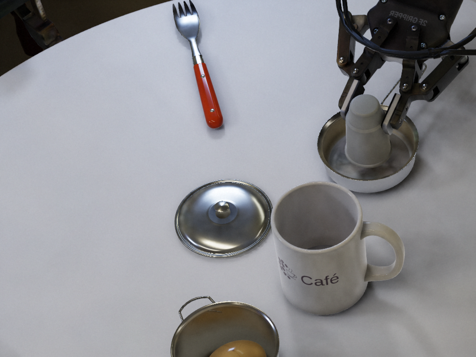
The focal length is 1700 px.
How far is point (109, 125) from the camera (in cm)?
174.8
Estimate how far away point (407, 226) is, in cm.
162.1
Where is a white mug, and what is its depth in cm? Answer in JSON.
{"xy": [325, 254], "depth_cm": 149.4}
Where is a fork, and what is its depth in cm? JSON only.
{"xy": [208, 92], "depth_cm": 174.5}
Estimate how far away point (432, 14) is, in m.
1.64
